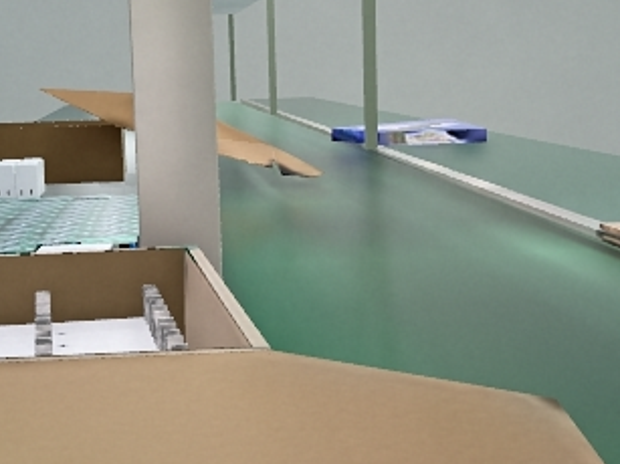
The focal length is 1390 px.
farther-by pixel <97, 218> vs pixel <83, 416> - 1.036 metres.
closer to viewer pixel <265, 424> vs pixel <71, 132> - Pixel <265, 424>.
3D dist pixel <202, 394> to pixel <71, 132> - 1.757 metres.
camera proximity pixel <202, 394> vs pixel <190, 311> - Pixel <202, 394>.
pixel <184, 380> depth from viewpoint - 0.396 metres.
